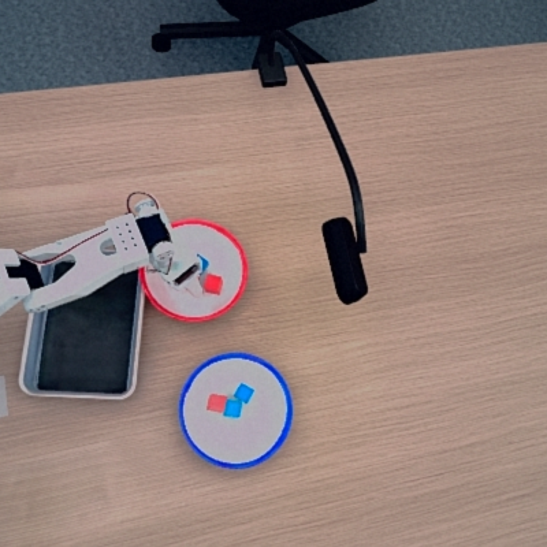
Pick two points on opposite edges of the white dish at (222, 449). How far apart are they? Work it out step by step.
Real span ≈ 14.1 cm
Edge pixels: (235, 352), (235, 469)
Span in the image = 469 - 352 = 117 px
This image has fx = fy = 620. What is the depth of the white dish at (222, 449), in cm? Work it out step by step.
Distance from the camera = focal length × real span / span in the image = 620 × 14.1 / 117 = 74.7 cm
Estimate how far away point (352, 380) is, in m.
0.83
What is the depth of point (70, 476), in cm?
74.5
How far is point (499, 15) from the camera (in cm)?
204.5
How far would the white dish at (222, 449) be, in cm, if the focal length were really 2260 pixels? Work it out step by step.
Distance from the camera = focal length × real span / span in the image = 2260 × 14.1 / 117 = 272.4 cm
